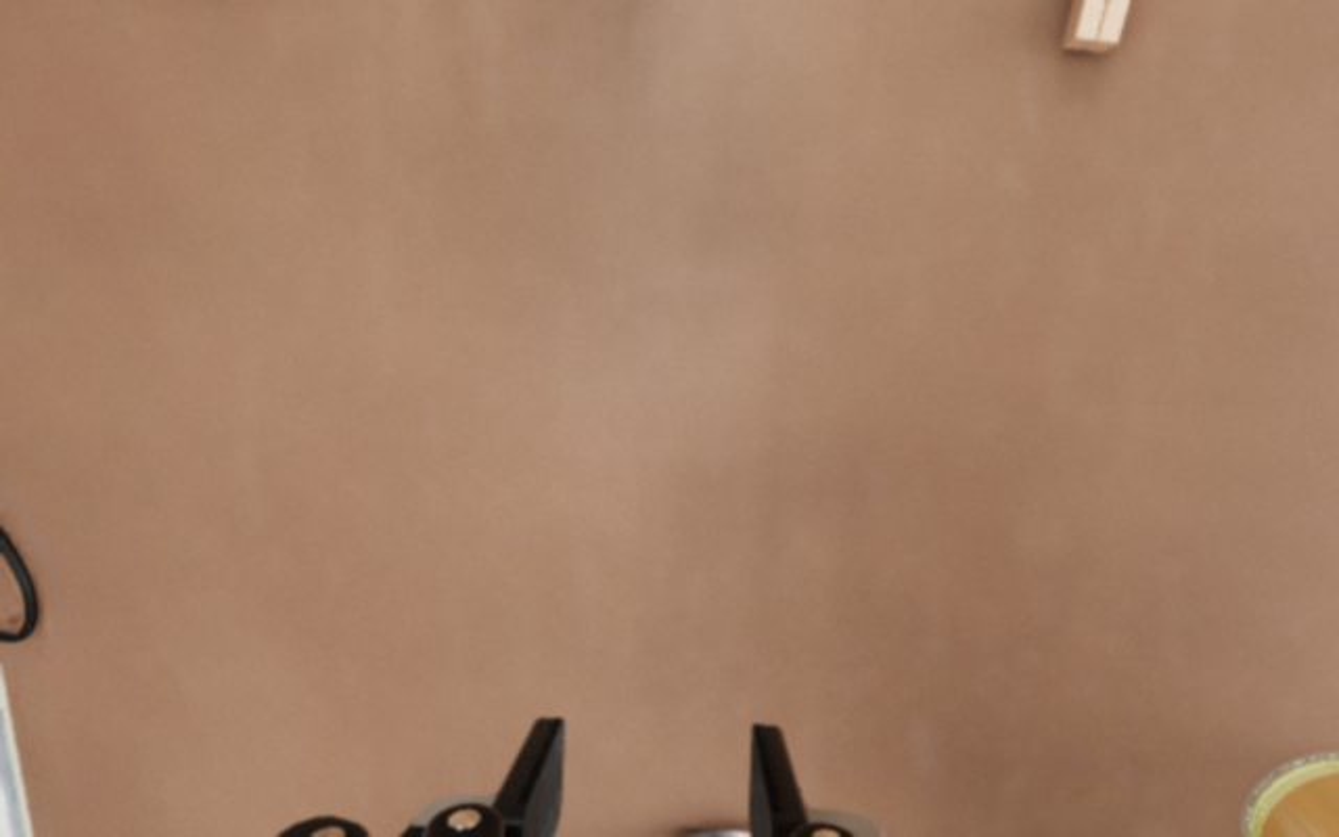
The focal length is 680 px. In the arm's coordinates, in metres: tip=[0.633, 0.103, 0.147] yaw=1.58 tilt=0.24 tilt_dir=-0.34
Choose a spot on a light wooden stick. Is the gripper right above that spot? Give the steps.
Light wooden stick: at (1101, 34)
Going straight down, the gripper lands at: (707, 508)
Gap right in the image ≈ 0.129 m
Gap up in the image ≈ 0.188 m
Image right, in the arm's axes = (cos(yaw), sin(yaw)) = (cos(1.58), sin(1.58)) = (-0.009, 1.000)
Image up, in the arm's axes = (-sin(yaw), cos(yaw)) = (-1.000, -0.009)
Move = gap right × image right + gap up × image up = 0.129 × (-0.009, 1.000) + 0.188 × (-1.000, -0.009) = (-0.189, 0.127) m
Goal = tip + move = (0.633, 0.103) + (-0.189, 0.127) = (0.444, 0.230) m
Length of the move = √((-0.189)² + 0.127²) = 0.228 m
Lined up (within 0.02 m)? 0.228 ≥ 0.02, so no
